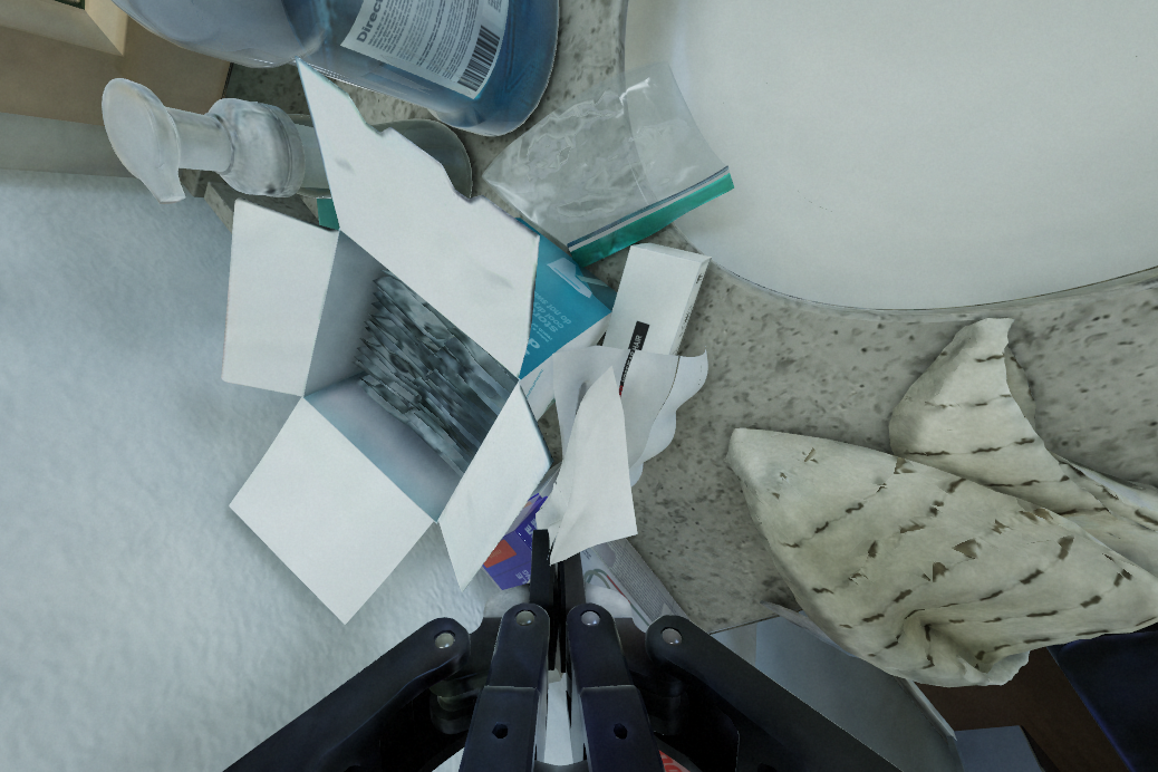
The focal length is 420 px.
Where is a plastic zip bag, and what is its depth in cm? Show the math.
Location: (630, 179)
Endpoints: (524, 217), (693, 119)
Span in pixels = sqrt((693 - 524)**2 + (217 - 119)**2) = 195 px
Physical span ~ 12.0 cm
Depth = focal length * physical span / span in pixels = 420 * 12.0 / 195 = 25.8 cm
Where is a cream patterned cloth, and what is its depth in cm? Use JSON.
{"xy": [1035, 570], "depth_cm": 19.5}
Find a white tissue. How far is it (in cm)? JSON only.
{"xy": [600, 426], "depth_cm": 11.8}
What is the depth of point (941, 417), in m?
0.224
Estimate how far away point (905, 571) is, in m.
0.213
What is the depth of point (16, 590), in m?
0.183
